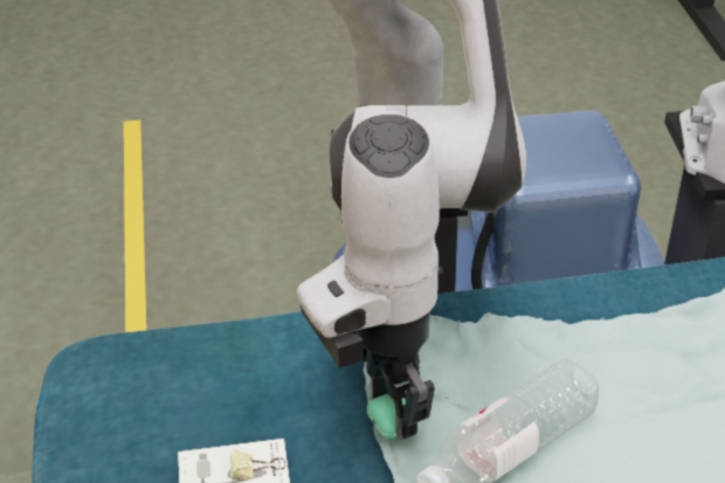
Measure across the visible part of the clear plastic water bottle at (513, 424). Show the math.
Physical size ≈ 6.8 cm
Endpoints: (497, 400), (533, 453)
Apparent size = sqrt((533 - 497)^2 + (453 - 400)^2) = 64 px
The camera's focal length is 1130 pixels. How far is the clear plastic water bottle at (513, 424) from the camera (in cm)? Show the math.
Distance = focal length * physical size / apparent size = 1130 * 6.8 / 64 = 120.1 cm
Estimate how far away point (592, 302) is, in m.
1.406
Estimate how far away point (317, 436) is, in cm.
123.6
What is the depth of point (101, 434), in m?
1.230
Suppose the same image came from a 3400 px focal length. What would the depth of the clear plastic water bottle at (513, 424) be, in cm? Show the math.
Distance = focal length * physical size / apparent size = 3400 * 6.8 / 64 = 361.2 cm
